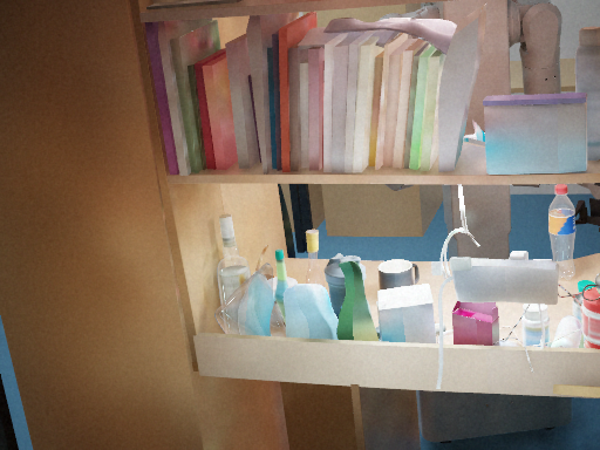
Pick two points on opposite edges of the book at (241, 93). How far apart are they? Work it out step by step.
Actual size ≈ 28.6 cm
Edge pixels: (235, 38), (250, 167)
Apparent size = √((250 − 235)² + (167 − 38)²) = 130 px
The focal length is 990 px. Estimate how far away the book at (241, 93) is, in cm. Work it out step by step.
Depth = focal length × actual size ÷ apparent size = 990 × 28.6 ÷ 130 = 217.8 cm
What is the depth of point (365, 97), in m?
2.036
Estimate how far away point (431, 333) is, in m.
2.304
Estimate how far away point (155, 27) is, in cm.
212.7
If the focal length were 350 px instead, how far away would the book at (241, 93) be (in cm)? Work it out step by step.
Depth = focal length × actual size ÷ apparent size = 350 × 28.6 ÷ 130 = 77.0 cm
